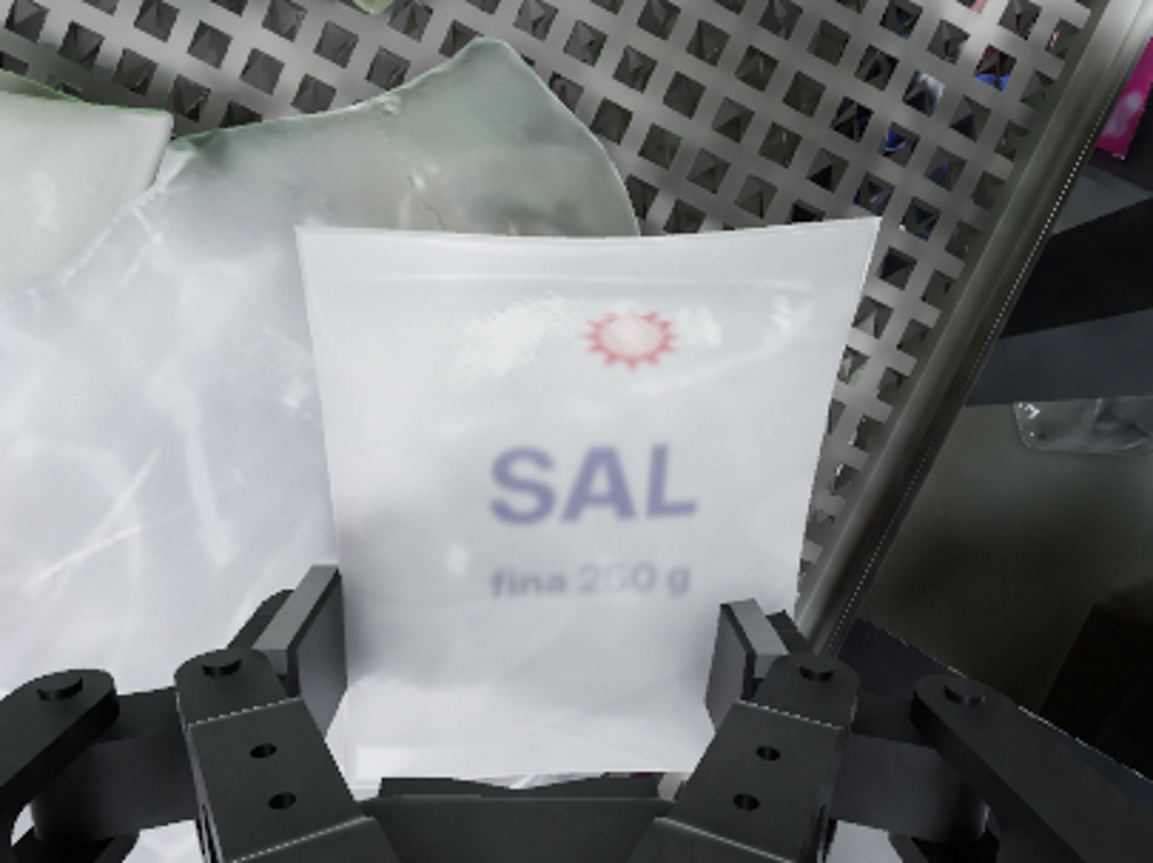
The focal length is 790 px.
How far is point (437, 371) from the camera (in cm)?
13.2
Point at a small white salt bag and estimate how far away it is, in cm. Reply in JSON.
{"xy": [664, 474], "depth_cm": 13.1}
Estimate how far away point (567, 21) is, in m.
0.32
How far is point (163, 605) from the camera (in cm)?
22.5
